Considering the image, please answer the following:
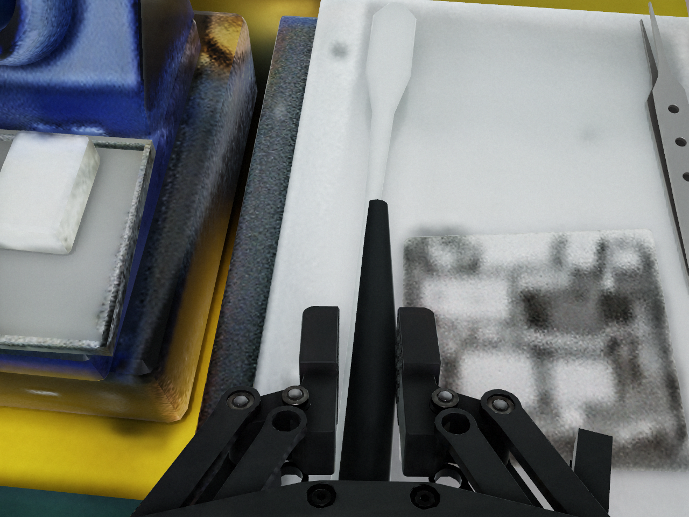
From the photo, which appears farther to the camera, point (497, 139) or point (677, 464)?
point (497, 139)

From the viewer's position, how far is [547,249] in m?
0.200

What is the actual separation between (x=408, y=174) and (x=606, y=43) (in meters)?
0.089

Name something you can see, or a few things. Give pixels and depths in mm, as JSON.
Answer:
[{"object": "white rectangular block", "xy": [61, 180], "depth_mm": 192}]

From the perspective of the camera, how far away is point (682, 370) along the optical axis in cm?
18.4

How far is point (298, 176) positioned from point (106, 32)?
0.217ft

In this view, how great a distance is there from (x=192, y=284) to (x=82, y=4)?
85 millimetres

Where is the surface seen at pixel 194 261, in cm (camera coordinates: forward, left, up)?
(22.4, 4.6, -0.1)

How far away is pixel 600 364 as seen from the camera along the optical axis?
0.598 ft

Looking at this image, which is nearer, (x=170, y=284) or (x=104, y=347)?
(x=104, y=347)

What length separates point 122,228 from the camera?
19.9 centimetres

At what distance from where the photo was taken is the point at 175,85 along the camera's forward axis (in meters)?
0.231

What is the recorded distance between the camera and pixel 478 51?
24.3 centimetres

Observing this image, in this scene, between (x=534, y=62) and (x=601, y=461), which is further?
(x=534, y=62)

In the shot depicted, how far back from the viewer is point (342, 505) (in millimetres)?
111

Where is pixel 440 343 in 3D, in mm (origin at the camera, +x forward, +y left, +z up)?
(185, -25, -22)

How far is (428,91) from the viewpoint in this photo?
0.234 metres

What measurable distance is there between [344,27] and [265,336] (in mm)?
119
